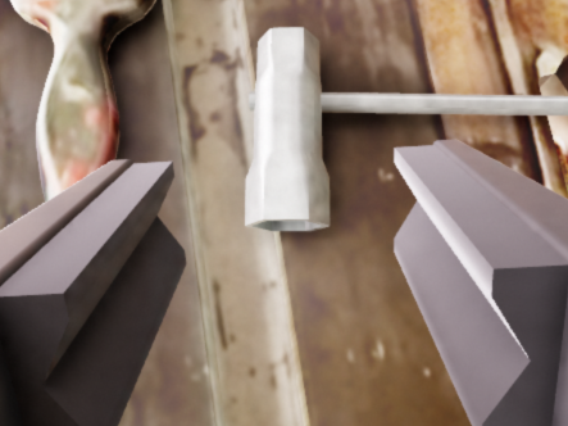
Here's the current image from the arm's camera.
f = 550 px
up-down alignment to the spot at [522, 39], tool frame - Up: 1.1 inches.
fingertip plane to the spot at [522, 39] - 3.6 inches.
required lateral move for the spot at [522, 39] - Right.
